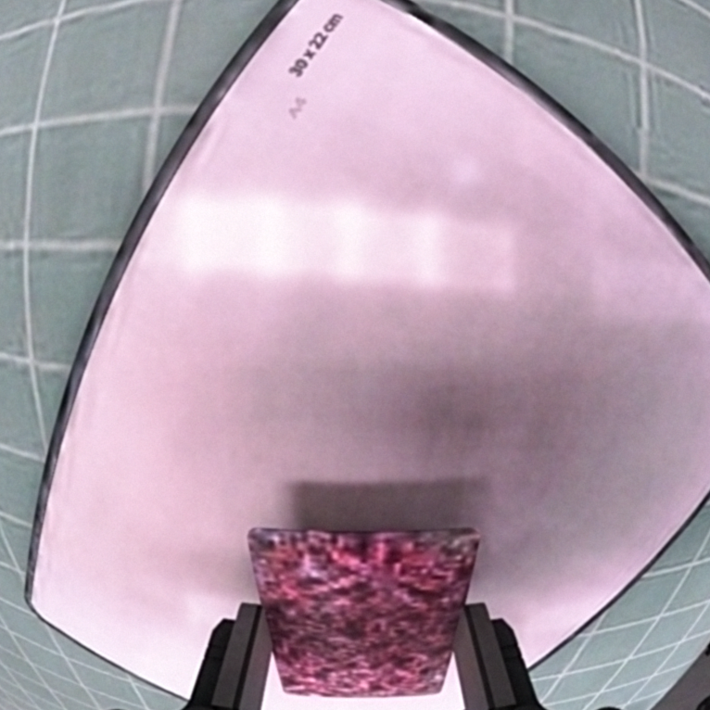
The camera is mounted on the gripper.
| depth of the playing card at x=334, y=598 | 10.0 cm |
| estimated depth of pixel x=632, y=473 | 11.9 cm |
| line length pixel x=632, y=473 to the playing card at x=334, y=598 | 10.5 cm |
